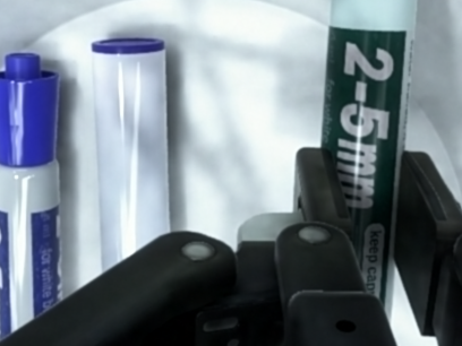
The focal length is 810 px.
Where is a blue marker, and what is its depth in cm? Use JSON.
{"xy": [34, 244], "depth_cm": 21.3}
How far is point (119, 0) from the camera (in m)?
0.22
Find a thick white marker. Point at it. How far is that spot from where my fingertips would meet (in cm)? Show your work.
Where the fingertips would meet: at (358, 191), depth ≈ 17.4 cm
Thick white marker: at (138, 80), depth ≈ 20.2 cm
Ahead = object depth - fingertip depth = 20.2 - 17.4 = 2.8 cm
Right of the fingertips ≈ -5.0 cm
Down from the fingertips ≈ -2.5 cm
Distance = √(ahead² + right² + down²) = √(2.8² + (-5.0)² + (-2.5)²) = 6.3 cm
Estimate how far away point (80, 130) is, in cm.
22.4
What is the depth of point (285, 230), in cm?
12.9
